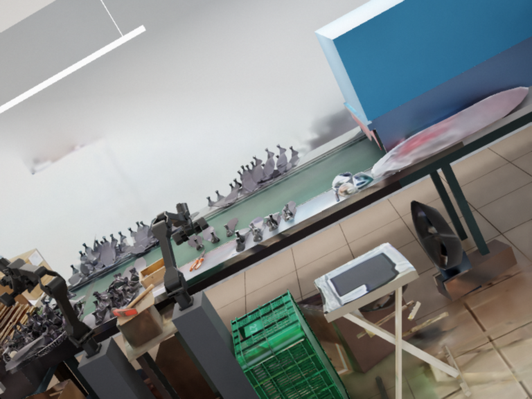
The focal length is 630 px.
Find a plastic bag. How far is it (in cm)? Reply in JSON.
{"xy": [477, 112], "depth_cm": 274.2}
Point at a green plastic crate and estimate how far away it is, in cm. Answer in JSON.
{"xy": [275, 352], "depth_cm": 252.4}
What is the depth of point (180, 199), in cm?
463.7
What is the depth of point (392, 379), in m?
2.913
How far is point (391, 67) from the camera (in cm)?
285.2
